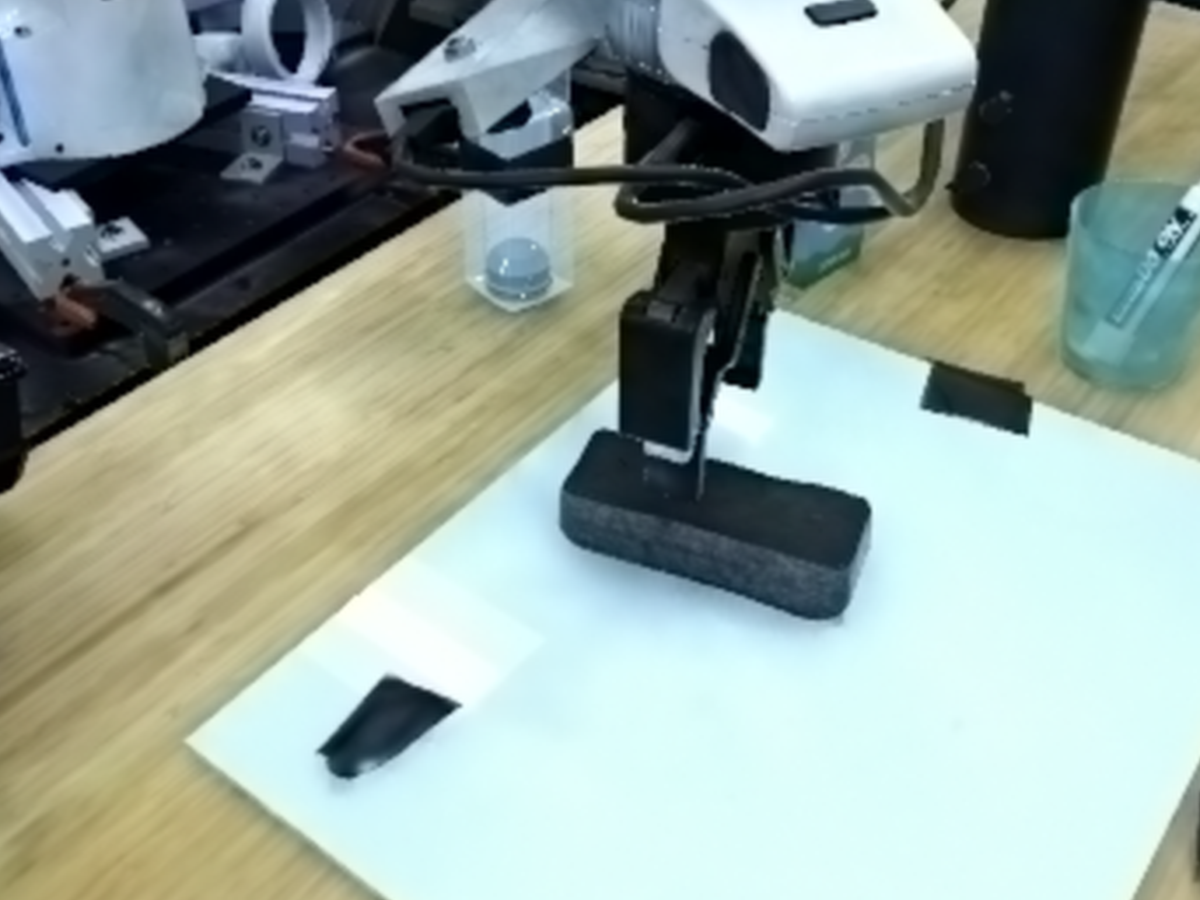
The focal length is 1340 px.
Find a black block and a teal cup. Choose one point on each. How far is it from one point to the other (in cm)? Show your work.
Black block: pixel (725, 534), depth ≈ 55.2 cm
Teal cup: pixel (1110, 285), depth ≈ 63.1 cm
Offset in the image plane ≈ 22.5 cm
Depth offset = 63.1 - 55.2 = 7.9 cm
Total distance = √(offset in the image plane² + depth offset²) = √(22.5² + 7.9²) = 23.8 cm
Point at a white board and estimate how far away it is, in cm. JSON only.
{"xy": [953, 894], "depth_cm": 44.7}
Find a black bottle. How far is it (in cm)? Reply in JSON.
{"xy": [1040, 40], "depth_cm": 71.6}
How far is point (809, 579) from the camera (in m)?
0.538
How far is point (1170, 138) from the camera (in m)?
0.874
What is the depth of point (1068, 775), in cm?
48.2
